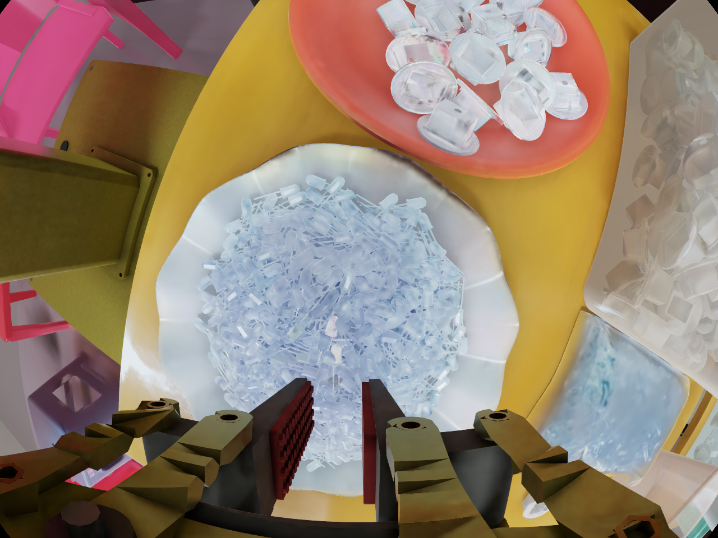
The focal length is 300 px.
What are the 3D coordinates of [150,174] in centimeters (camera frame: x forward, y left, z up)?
(36.1, 30.8, 14.0)

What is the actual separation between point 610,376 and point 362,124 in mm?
211

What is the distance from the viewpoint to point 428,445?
0.152ft

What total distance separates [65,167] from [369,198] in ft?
1.130

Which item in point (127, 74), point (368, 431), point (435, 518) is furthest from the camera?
point (127, 74)

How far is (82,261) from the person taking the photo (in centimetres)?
28.6

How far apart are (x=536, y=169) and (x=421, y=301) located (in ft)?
0.289

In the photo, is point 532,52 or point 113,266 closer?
point 532,52

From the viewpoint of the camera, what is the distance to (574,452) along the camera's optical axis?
14.3 centimetres

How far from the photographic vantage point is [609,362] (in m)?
0.142

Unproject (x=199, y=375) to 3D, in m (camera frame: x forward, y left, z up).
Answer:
(0.150, 0.091, -0.061)

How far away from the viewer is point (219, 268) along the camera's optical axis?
0.140m

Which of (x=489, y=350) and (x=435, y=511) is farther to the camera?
(x=489, y=350)

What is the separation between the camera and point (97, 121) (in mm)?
352

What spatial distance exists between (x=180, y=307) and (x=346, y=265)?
0.094m

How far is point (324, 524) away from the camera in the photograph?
30 mm

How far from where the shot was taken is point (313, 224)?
132 millimetres
